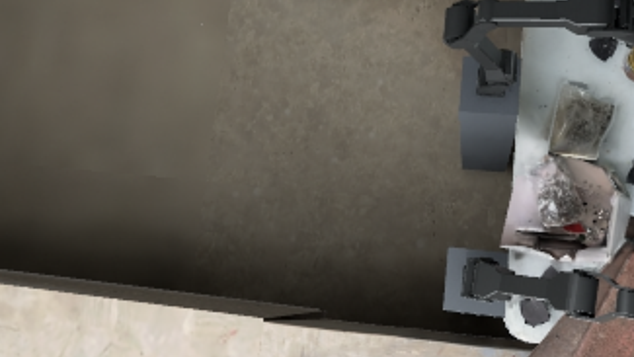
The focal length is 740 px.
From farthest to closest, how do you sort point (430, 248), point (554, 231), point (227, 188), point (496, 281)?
point (227, 188) → point (430, 248) → point (554, 231) → point (496, 281)

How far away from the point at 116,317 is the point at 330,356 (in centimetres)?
52.8

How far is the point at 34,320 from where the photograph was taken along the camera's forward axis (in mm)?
1831

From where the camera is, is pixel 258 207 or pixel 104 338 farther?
pixel 258 207

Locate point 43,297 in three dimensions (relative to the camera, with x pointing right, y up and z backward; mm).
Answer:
(-670, -290, -1835)

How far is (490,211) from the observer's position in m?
2.41

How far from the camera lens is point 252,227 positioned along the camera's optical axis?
8.385 feet

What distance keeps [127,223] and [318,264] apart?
0.71 m

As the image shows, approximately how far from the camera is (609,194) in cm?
162.6

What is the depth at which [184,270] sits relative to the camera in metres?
2.58

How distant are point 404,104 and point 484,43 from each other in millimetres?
1046

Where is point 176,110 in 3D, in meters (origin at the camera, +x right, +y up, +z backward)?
(-0.511, 0.250, -2.669)

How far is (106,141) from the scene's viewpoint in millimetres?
2709

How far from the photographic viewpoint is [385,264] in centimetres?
245.1

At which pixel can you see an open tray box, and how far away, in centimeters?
(617,211), 157.6 centimeters

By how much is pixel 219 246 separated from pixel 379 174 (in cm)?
60.7

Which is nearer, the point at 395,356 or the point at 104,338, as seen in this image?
the point at 395,356

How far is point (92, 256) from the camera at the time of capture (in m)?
2.66
